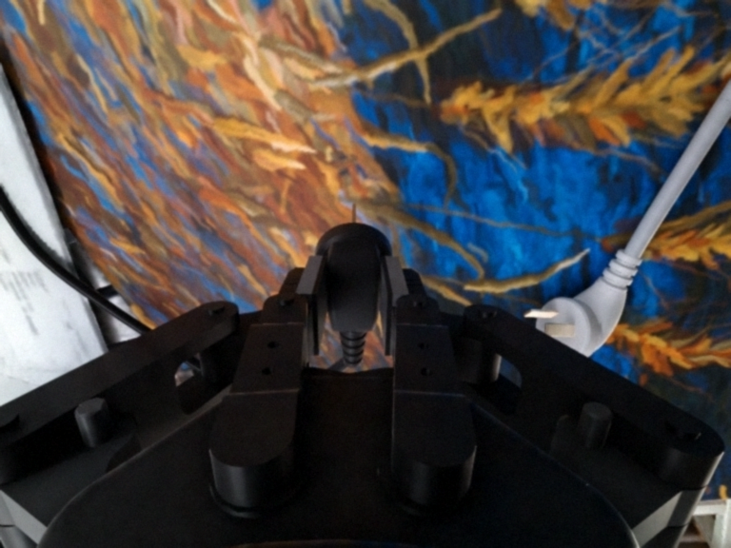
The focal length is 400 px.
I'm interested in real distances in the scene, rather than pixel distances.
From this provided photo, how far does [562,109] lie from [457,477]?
0.168 m

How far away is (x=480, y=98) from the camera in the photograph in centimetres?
17.3

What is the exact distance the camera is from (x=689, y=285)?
0.201 meters

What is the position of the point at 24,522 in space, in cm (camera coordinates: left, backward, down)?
(5.6, -6.6, 4.1)

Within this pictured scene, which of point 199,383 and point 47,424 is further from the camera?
point 199,383

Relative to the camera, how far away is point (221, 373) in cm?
10.8

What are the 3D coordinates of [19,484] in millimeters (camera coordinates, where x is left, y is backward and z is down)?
(57, -67, 35)

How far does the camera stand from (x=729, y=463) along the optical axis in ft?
0.828

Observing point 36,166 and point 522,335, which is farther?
point 36,166

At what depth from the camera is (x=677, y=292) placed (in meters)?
0.203

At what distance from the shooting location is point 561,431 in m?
0.080

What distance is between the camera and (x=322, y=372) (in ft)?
0.285

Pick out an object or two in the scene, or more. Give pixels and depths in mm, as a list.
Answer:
- white power cord plug [571,316]: 196 mm
- light grey power cable [654,211]: 173 mm
- black power cord plug [359,252]: 150 mm

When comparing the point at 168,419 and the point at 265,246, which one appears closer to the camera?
the point at 168,419

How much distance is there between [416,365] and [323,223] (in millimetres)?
144

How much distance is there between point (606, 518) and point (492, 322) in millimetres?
53

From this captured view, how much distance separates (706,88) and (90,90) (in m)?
0.272

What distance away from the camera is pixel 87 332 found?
0.857 feet
